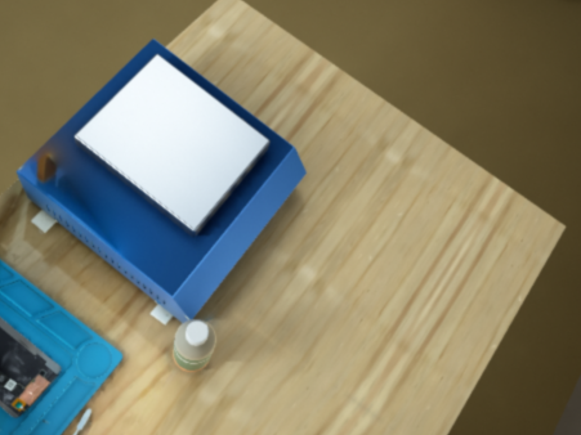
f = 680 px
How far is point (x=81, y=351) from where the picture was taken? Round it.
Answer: 32 in
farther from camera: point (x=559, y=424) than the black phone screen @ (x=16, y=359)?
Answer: yes
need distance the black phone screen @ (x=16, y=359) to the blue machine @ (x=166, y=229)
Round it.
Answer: 9 in
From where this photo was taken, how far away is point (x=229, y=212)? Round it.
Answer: 32 in
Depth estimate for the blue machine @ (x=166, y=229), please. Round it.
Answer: 32 in
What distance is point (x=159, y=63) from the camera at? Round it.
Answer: 34 in
